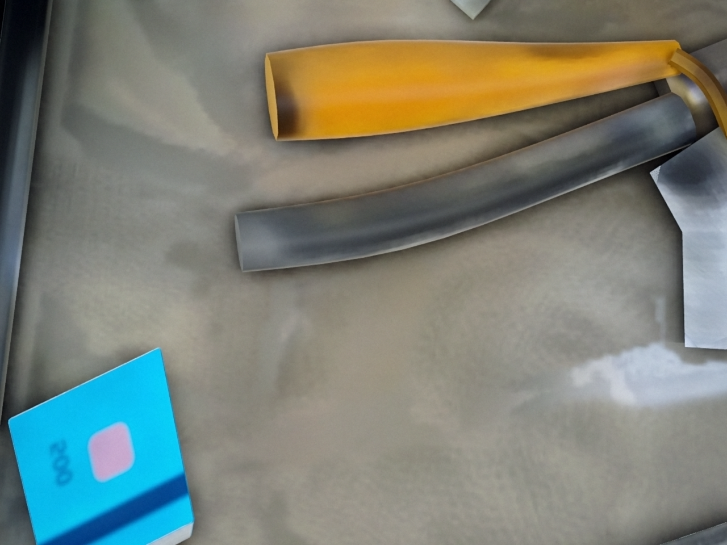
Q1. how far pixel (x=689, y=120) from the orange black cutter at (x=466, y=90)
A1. around 6 centimetres

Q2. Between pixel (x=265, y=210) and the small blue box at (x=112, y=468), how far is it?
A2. around 8 centimetres

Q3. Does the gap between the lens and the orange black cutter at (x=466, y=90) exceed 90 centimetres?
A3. no

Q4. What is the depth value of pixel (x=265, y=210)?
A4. around 40 centimetres

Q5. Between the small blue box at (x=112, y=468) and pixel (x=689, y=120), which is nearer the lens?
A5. the small blue box at (x=112, y=468)

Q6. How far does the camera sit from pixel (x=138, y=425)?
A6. around 36 centimetres

